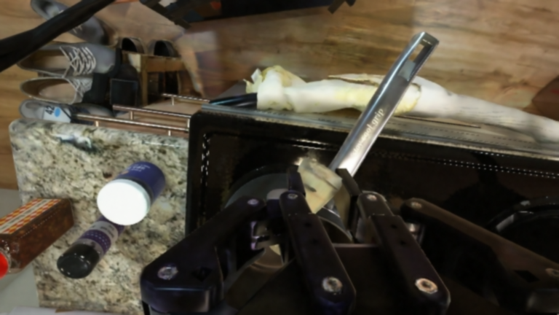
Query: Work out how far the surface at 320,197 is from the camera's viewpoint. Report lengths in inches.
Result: 6.7 inches
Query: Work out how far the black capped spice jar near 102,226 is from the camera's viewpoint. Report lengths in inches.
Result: 16.5 inches
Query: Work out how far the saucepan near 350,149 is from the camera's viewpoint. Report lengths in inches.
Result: 10.6 inches
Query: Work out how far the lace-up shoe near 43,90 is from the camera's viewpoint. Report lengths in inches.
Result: 29.7 inches
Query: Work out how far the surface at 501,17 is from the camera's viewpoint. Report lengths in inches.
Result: 47.0 inches
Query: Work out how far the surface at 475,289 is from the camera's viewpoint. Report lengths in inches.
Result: 4.0 inches
